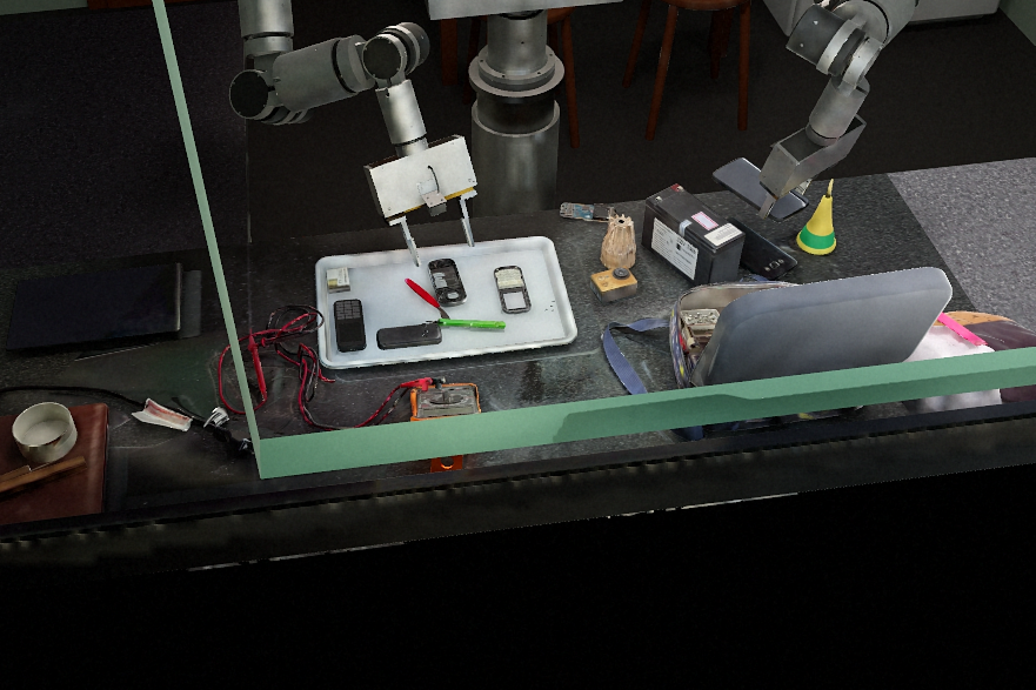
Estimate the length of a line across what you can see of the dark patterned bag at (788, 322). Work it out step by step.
Actual size: about 47.8 cm
Opposite edges: (603, 345), (947, 303)
Size in pixels = sqrt((947 - 603)^2 + (345 - 303)^2) = 347 px
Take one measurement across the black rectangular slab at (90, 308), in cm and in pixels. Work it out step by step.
Actual size: about 26.1 cm
Opposite edges: (10, 317), (181, 298)
Size in pixels = sqrt((181 - 10)^2 + (317 - 298)^2) = 172 px
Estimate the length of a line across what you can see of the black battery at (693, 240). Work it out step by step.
Actual size: about 17.4 cm
Opposite edges: (645, 205), (737, 272)
Size in pixels = sqrt((737 - 645)^2 + (272 - 205)^2) = 114 px
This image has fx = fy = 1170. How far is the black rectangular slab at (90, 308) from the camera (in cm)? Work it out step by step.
Depth = focal length * actual size / size in pixels = 1170 * 26.1 / 172 = 177.5 cm
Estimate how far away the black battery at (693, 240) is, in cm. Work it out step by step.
Depth = focal length * actual size / size in pixels = 1170 * 17.4 / 114 = 178.6 cm
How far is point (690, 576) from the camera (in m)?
1.682
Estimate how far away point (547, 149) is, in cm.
209.1
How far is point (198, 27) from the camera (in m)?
2.418
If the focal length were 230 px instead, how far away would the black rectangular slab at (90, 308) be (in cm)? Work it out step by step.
Depth = focal length * actual size / size in pixels = 230 * 26.1 / 172 = 34.9 cm
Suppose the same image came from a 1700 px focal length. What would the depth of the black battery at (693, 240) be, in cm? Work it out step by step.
Depth = focal length * actual size / size in pixels = 1700 * 17.4 / 114 = 259.5 cm
